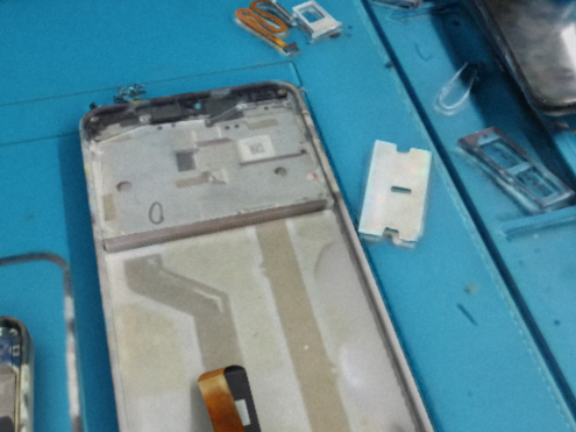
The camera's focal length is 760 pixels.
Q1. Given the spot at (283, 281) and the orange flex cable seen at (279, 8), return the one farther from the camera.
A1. It's the orange flex cable seen at (279, 8).

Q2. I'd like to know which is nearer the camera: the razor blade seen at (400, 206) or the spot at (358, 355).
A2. The spot at (358, 355) is the nearer one.

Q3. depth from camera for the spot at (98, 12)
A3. Its depth is about 30.7 centimetres.

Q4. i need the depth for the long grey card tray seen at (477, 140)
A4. Close to 25.8 centimetres.

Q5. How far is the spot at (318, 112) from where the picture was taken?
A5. Maybe 27.2 centimetres.

